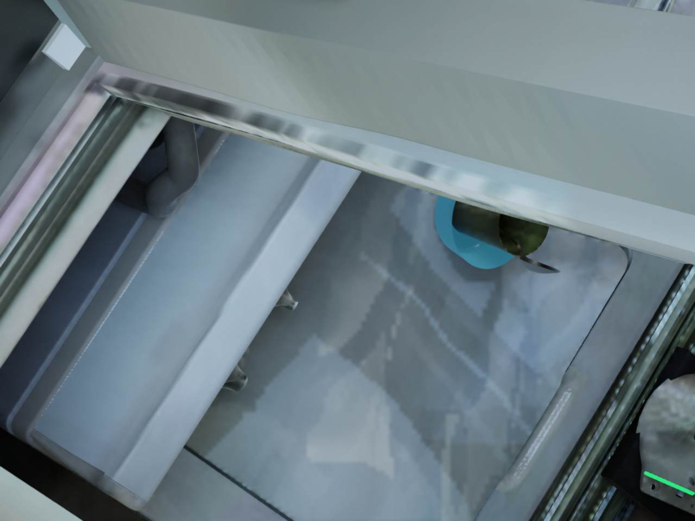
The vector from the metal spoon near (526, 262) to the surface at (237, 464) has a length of 0.38 meters.
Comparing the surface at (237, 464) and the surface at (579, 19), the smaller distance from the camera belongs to the surface at (579, 19).
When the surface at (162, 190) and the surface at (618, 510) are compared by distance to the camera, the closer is the surface at (162, 190).
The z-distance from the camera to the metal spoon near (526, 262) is 2.00 meters.
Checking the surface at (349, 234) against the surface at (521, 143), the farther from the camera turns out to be the surface at (349, 234).
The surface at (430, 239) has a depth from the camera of 2.09 meters.
